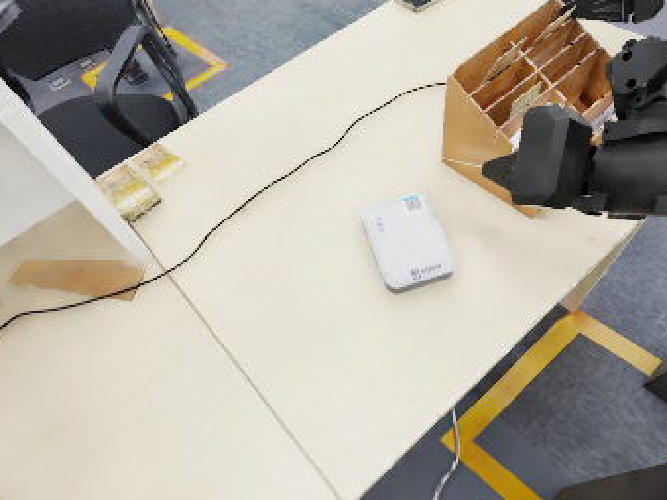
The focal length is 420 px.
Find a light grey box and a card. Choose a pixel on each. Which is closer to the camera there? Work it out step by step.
Light grey box: at (414, 245), depth ≈ 49.2 cm
Card: at (162, 172), depth ≈ 63.5 cm
Compare the depths: 49.2 < 63.5
Answer: light grey box
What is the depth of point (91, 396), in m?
0.472
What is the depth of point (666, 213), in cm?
26.9
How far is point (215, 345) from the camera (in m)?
0.486
